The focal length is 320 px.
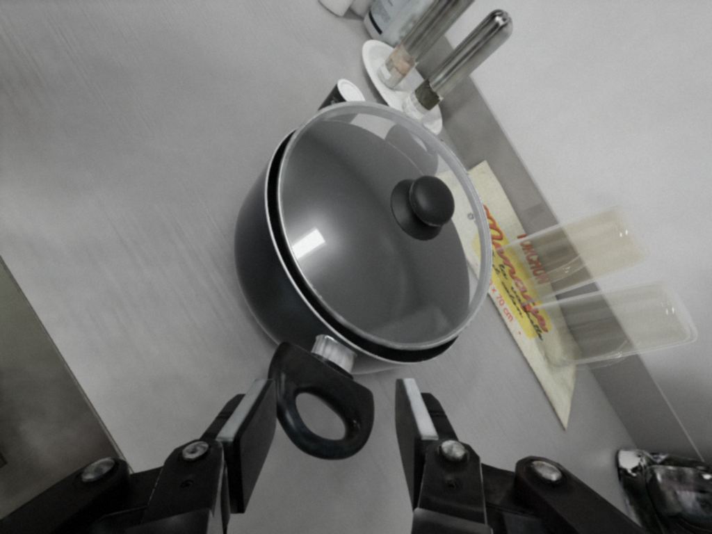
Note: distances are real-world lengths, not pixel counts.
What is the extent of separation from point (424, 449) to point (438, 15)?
663 millimetres

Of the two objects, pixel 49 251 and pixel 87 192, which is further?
pixel 87 192

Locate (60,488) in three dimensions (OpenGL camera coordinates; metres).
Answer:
(-0.059, -0.045, -0.064)

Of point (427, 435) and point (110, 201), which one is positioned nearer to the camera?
point (427, 435)

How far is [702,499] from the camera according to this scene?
0.549 m

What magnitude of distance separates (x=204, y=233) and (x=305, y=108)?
0.266 m

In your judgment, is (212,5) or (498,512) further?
(212,5)

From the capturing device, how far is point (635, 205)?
0.613 metres

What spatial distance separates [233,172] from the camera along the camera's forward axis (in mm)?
344

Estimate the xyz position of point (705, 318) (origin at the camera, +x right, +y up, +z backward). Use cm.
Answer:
(67.0, -9.9, -61.1)

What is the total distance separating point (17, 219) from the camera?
0.220 meters

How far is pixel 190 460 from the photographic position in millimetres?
72

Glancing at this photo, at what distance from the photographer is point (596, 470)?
595 mm

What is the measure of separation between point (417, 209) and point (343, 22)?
1.915 ft

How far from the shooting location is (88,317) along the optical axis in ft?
0.735

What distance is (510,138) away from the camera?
69.8 cm

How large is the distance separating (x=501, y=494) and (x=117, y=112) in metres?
0.383

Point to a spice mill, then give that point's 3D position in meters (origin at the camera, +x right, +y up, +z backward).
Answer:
[393, 62], at (0.071, 0.389, -0.607)
